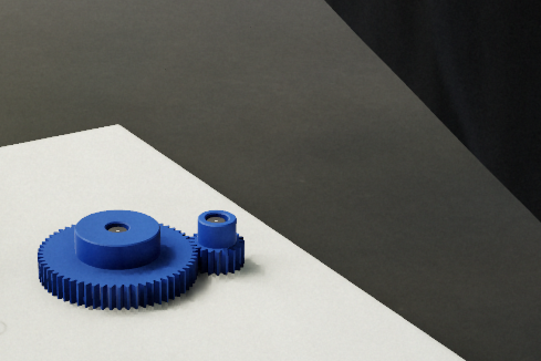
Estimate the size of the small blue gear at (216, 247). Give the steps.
Physical span ≈ 2.7 cm
Endpoints: (216, 210), (216, 275)
Span in pixels = 275 - 210 = 65 px
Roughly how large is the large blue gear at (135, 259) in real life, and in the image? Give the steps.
Physical span ≈ 6.2 cm
Endpoints: (37, 259), (198, 259)
Span in pixels = 198 - 37 = 161 px
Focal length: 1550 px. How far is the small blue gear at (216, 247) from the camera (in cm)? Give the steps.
Depth = focal length × physical span / span in pixels = 1550 × 2.7 / 65 = 64.4 cm
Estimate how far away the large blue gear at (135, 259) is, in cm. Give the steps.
Depth = focal length × physical span / span in pixels = 1550 × 6.2 / 161 = 59.7 cm
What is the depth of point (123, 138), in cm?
73.8
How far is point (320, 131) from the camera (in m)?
0.777
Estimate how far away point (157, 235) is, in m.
0.603
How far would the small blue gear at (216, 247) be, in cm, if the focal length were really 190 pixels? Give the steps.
Depth = focal length × physical span / span in pixels = 190 × 2.7 / 65 = 7.9 cm
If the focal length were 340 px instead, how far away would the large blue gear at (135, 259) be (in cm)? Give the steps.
Depth = focal length × physical span / span in pixels = 340 × 6.2 / 161 = 13.1 cm
